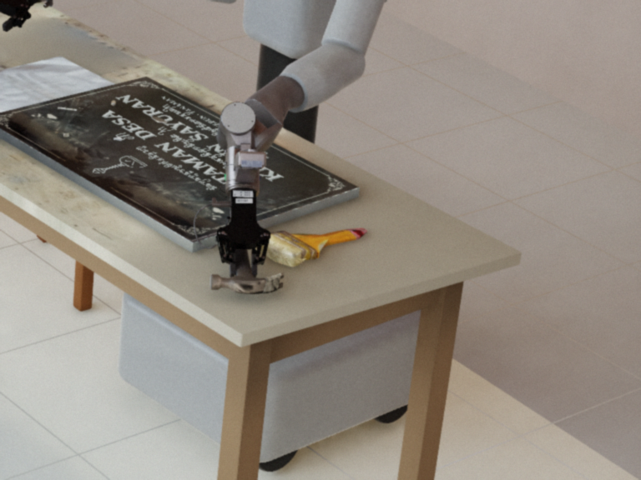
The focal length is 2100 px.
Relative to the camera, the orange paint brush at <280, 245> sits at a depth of 3.59 m.
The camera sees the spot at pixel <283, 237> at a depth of 3.64 m.
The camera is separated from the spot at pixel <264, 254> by 3.49 m.
